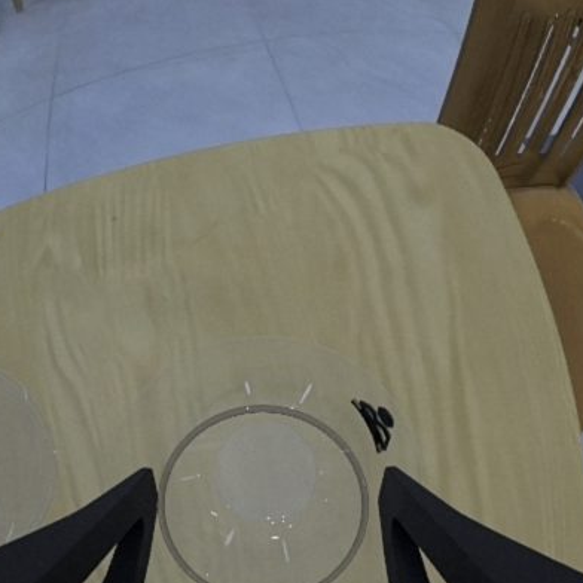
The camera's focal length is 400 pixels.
- Work out how far the clear glass seen at <258, 504> is from the camera's viewpoint. [cm] Roughly is fine.
- 15 cm
- Check if the spot at pixel <127, 546> is closer to camera than the spot at pixel <553, 174>.
- Yep
- The spot at pixel <153, 504> further away than the spot at pixel <473, 534>?
- Yep
- Tell me the distance between the clear glass seen at <258, 504> and the spot at pixel <455, 551>. [cm] Roughly is fine.
- 11 cm
- Distance of the spot at pixel <153, 504> relative to the spot at pixel <473, 534> in cm? Roughly is fine.
- 9 cm
- From the camera, how far is the spot at pixel <449, 98> in cm? Roughly is fine.
- 41 cm
- What's the depth of the spot at pixel <561, 17> in this frame in cm? Roughly is fine.
- 34 cm
- Between the spot at pixel <553, 174> and the spot at pixel <561, 17>, what's the distance in cm? Roughly is fine.
- 34 cm
